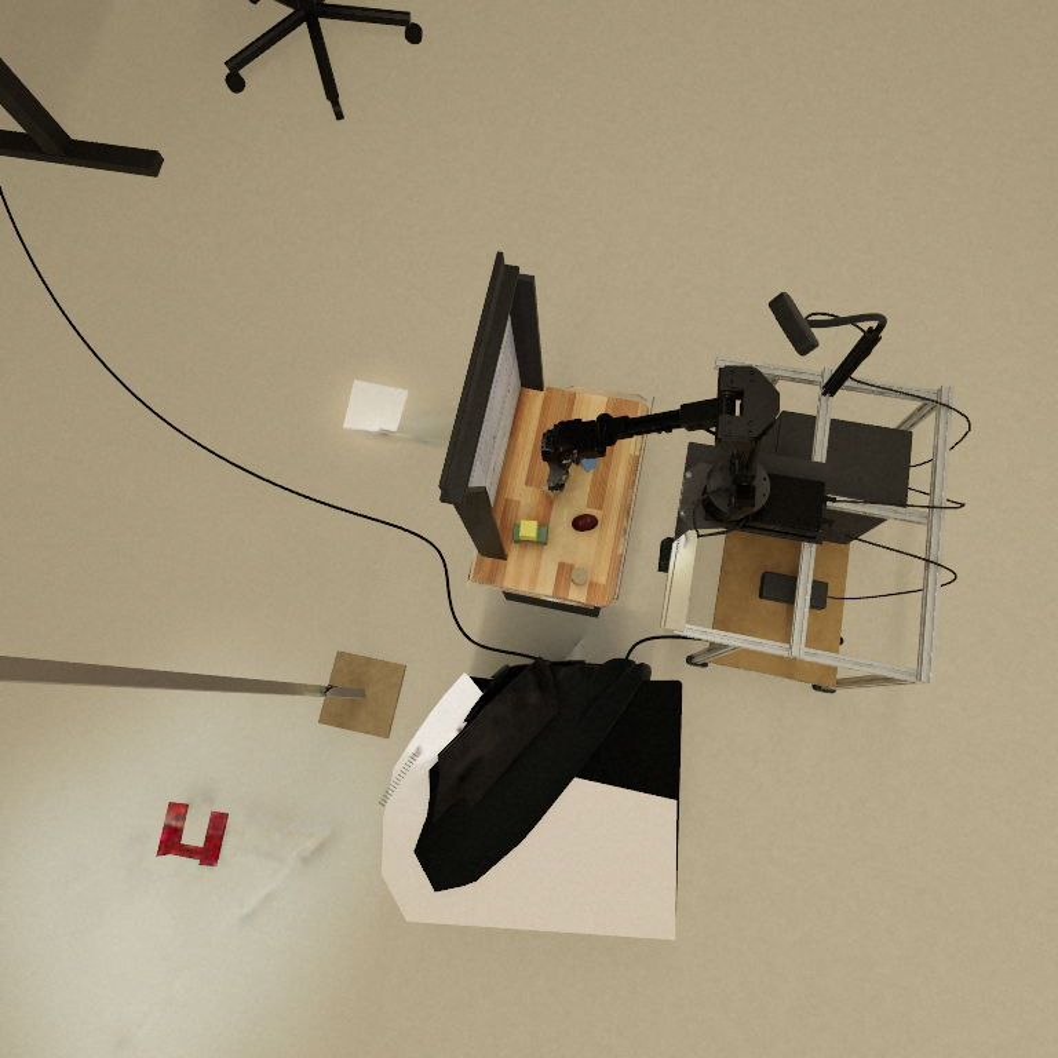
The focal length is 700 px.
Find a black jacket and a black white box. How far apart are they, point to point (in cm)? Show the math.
Black jacket: at (524, 719), depth ≈ 118.5 cm
Black white box: at (591, 880), depth ≈ 115.4 cm
Difference in the image plane ≈ 28.2 cm
Depth difference = 118.5 - 115.4 = 3.1 cm
Straight-line distance = √(difference in the image plane² + depth difference²) = √(28.2² + 3.1²) = 28.4 cm
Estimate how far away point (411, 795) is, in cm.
120.4
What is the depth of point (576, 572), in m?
1.207
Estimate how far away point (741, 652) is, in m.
1.542
